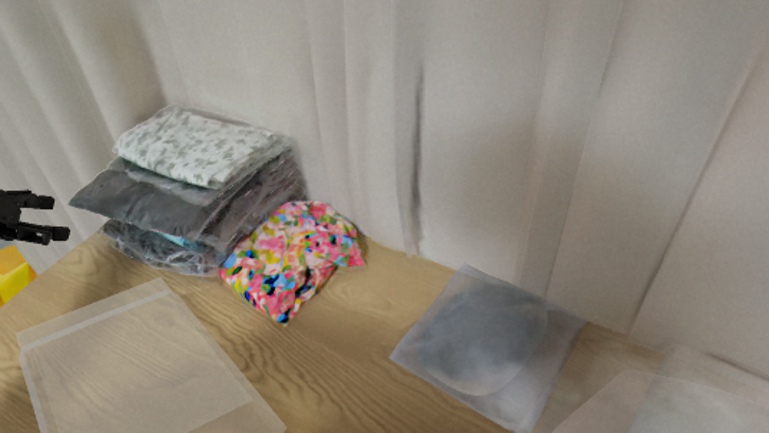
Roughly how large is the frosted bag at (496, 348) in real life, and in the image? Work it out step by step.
Physical size ≈ 20.5 cm
Endpoints: (426, 310), (556, 380)
Size in the image = √((556 − 426)² + (380 − 310)²) = 148 px
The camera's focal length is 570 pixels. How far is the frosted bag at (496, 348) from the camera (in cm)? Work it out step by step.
Distance from the camera = focal length × physical size / size in the image = 570 × 20.5 / 148 = 79.0 cm
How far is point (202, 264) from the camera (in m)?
0.91
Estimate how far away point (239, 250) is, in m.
0.93
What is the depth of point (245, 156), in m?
0.88
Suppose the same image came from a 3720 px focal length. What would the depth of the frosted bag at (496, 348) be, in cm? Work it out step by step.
Distance from the camera = focal length × physical size / size in the image = 3720 × 20.5 / 148 = 515.3 cm
